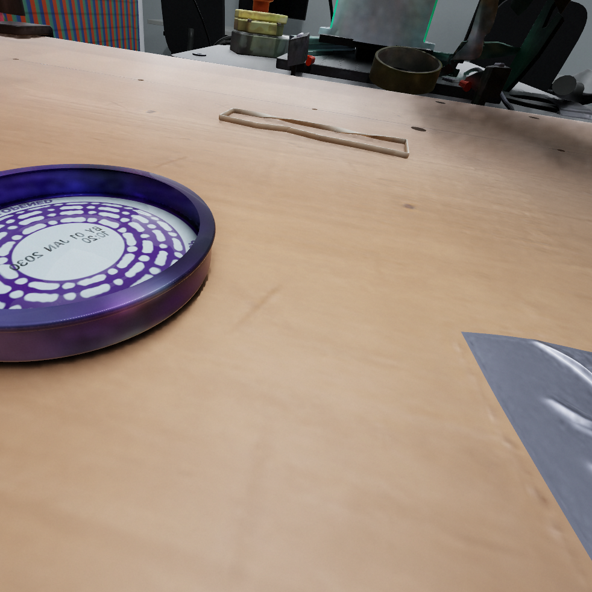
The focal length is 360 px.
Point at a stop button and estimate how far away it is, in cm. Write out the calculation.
Location: (261, 30)
Edges: (234, 19), (283, 25)
Size in the image = √((283 - 234)² + (25 - 19)²) = 49 px
Actual size ≈ 8.3 cm
Distance = focal length · actual size / size in the image = 360 · 8.3 / 49 = 61.0 cm
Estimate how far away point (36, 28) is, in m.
0.381
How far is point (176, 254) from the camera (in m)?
0.090
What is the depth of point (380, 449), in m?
0.056
